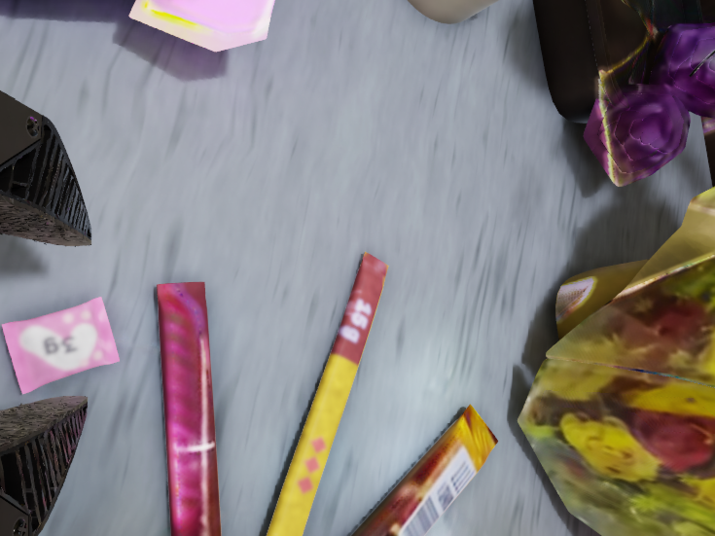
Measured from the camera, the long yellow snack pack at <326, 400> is 0.295 meters away.
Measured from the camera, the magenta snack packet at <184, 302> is 0.263 meters away.
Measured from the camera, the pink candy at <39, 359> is 0.229 meters away.
